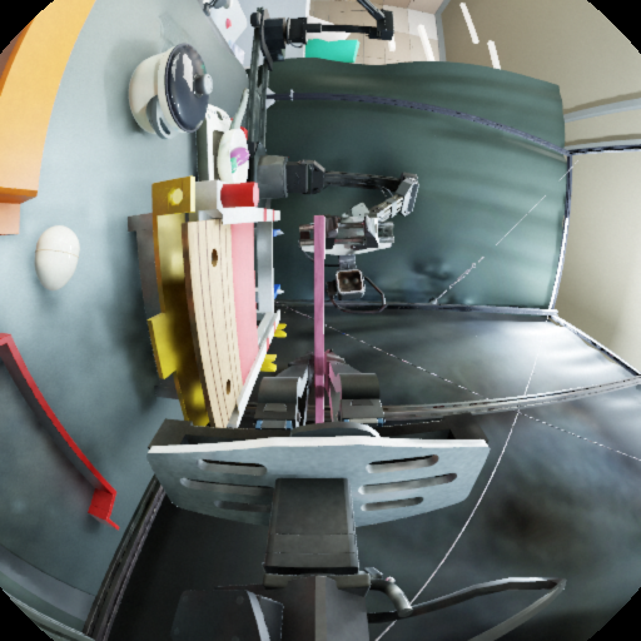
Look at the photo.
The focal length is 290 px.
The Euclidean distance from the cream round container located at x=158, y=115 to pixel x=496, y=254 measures one hundred fifteen centimetres.
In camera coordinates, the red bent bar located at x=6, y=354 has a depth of eleven centimetres.
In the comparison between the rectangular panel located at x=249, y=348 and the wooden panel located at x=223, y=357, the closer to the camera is the wooden panel.
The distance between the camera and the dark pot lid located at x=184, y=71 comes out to twenty centimetres.
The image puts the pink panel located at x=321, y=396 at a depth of nineteen centimetres.
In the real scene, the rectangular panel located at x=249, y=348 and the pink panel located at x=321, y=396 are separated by twenty-three centimetres, point to point.
